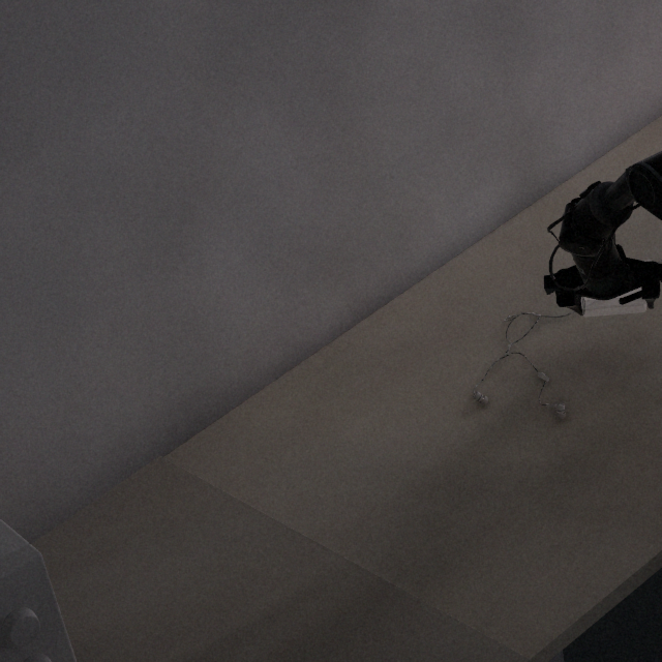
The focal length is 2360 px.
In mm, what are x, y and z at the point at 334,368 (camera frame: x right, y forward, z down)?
(5, 3341, 54)

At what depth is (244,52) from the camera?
3.11 m

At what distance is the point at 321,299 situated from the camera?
132.21 inches

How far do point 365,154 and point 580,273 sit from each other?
15.81 inches

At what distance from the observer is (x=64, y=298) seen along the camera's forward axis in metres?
3.03

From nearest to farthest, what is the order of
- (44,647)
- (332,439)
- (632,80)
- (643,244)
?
1. (44,647)
2. (332,439)
3. (643,244)
4. (632,80)

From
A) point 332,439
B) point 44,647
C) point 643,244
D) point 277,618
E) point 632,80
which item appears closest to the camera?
point 44,647

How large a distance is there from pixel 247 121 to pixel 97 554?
2.000ft

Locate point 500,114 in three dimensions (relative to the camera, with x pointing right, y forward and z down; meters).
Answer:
(0.251, 3.496, -0.321)

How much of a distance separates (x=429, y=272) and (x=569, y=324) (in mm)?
269

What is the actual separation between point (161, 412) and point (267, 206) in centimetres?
31.6

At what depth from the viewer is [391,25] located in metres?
3.28

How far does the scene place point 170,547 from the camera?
3062mm

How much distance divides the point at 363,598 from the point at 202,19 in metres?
0.77

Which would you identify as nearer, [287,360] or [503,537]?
[503,537]

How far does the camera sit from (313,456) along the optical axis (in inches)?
125.12

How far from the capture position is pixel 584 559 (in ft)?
9.52

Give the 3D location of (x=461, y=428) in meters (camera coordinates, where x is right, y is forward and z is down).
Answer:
(0.176, 3.169, 0.131)

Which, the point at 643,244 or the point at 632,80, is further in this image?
the point at 632,80

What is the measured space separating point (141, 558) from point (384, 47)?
0.80 m

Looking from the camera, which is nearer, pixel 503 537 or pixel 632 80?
pixel 503 537

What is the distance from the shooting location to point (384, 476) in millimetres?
3114

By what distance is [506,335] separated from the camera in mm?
3322
